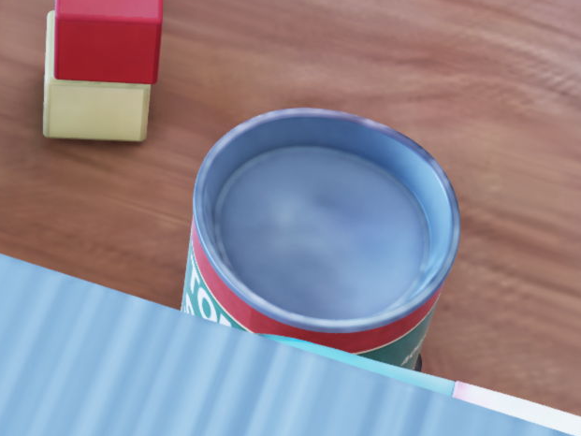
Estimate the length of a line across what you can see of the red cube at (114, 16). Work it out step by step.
True span: about 3.1 cm
Endpoints: (54, 14), (162, 18)
Apparent span = sqrt((162 - 54)^2 + (18 - 14)^2) = 108 px
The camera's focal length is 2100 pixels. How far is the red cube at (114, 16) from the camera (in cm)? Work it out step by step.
Depth = focal length * true span / apparent span = 2100 * 3.1 / 108 = 60.3 cm
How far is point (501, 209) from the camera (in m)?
0.639
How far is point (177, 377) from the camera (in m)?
0.234
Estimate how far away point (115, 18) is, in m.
0.597
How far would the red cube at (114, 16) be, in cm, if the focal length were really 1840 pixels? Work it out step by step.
Depth = focal length * true span / apparent span = 1840 * 3.1 / 108 = 52.8 cm
